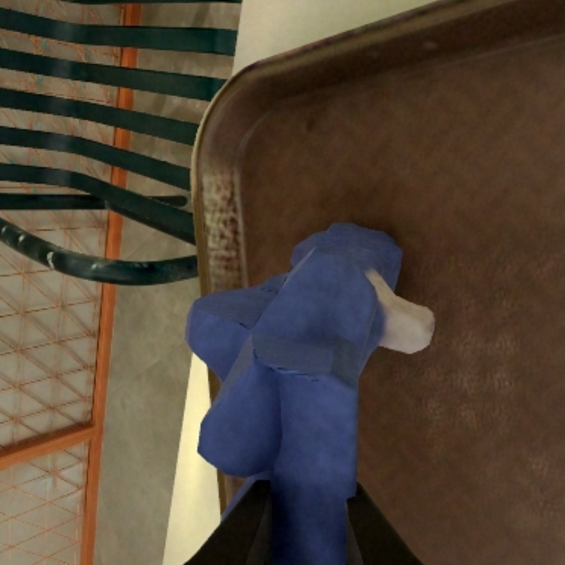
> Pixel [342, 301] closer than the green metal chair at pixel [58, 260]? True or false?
true
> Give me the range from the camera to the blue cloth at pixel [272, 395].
103 millimeters
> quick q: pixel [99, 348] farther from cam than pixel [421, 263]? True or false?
true
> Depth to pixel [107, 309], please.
1692 millimeters
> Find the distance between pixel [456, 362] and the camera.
260 millimeters
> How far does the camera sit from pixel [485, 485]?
257 millimeters
